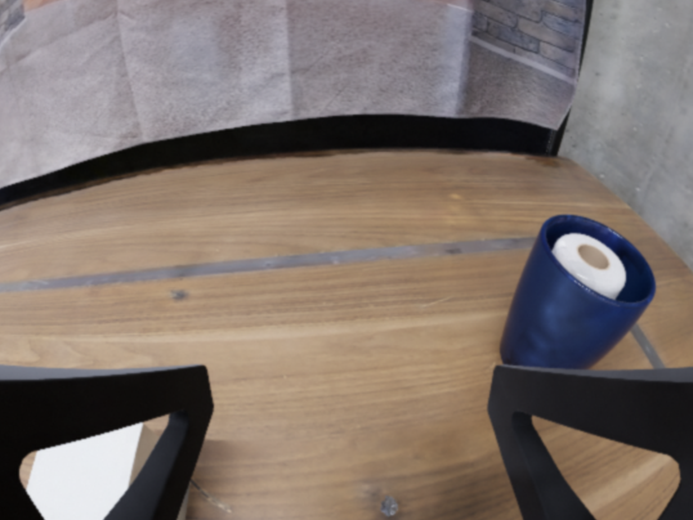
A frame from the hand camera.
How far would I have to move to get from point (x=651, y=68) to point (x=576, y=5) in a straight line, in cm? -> The distance is about 17.1 centimetres.
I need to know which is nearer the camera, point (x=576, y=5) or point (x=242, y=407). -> Point (x=242, y=407), I think.
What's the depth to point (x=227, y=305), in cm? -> Close to 26.5 centimetres.
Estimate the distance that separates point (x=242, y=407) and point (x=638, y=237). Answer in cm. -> My estimate is 52.7 centimetres.
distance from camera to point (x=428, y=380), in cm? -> It's roughly 21.5 centimetres from the lens.
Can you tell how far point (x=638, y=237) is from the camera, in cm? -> Around 35.2 centimetres.
